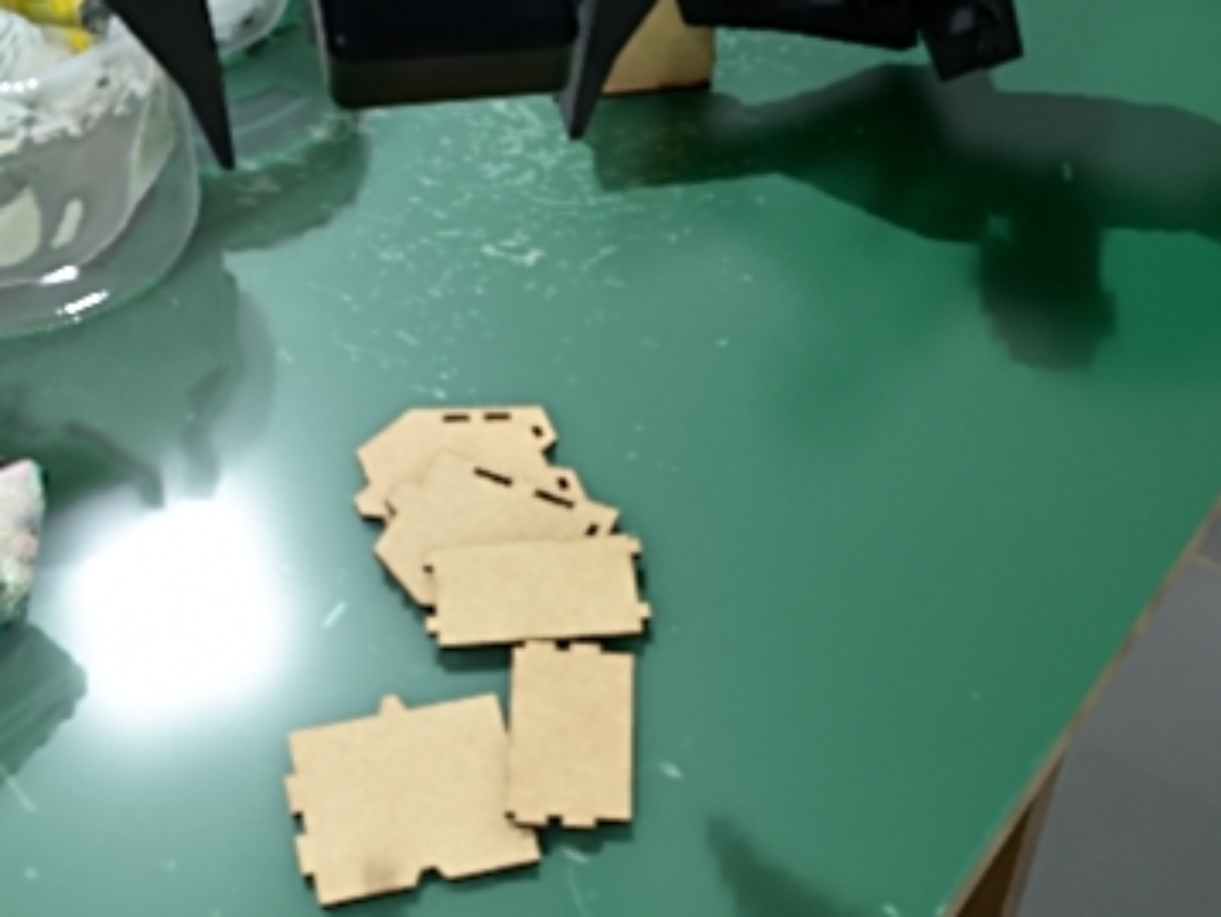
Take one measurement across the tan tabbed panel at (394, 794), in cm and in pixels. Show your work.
Real size ≈ 5.4 cm
Endpoints: (293, 816), (507, 771)
Size in the image = sqrt((507 - 293)^2 + (816 - 771)^2) = 219 px
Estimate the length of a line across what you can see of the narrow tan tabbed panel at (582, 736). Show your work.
Real size ≈ 3.1 cm
Endpoints: (509, 736), (630, 736)
Size in the image = 630 - 509 = 121 px
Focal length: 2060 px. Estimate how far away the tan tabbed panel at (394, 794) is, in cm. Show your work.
Distance = focal length * real size / size in the image = 2060 * 5.4 / 219 = 50.8 cm
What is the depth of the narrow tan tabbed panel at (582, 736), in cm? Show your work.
Distance = focal length * real size / size in the image = 2060 * 3.1 / 121 = 52.8 cm
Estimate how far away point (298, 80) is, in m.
0.699
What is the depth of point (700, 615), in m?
0.562
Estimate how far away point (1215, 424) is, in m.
0.625
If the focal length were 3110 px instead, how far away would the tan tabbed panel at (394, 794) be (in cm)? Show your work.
Distance = focal length * real size / size in the image = 3110 * 5.4 / 219 = 76.7 cm
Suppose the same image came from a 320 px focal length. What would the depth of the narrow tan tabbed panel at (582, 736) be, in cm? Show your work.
Distance = focal length * real size / size in the image = 320 * 3.1 / 121 = 8.2 cm
